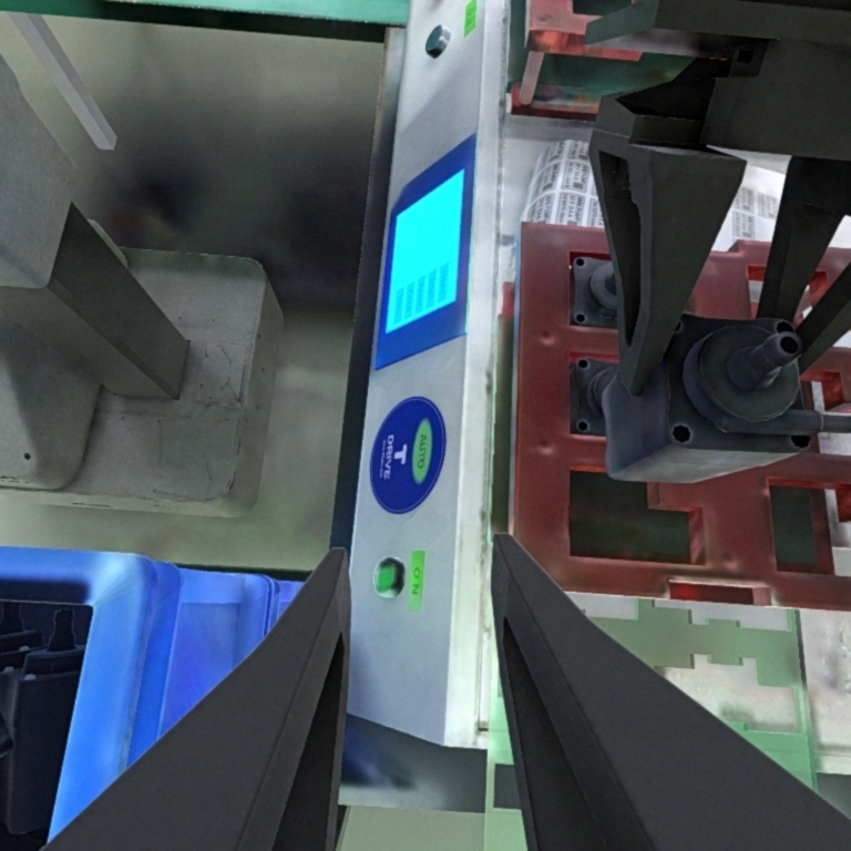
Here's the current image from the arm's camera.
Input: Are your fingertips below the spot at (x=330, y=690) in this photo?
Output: no
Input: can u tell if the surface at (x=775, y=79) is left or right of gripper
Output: right
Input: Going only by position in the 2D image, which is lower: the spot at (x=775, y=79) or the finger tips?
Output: the finger tips
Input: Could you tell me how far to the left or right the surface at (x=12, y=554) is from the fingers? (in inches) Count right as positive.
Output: -4.9
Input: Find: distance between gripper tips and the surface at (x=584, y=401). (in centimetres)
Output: 21.6
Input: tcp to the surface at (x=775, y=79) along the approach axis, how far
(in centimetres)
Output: 6.1
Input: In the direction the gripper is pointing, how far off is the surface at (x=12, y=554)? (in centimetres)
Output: 5.5
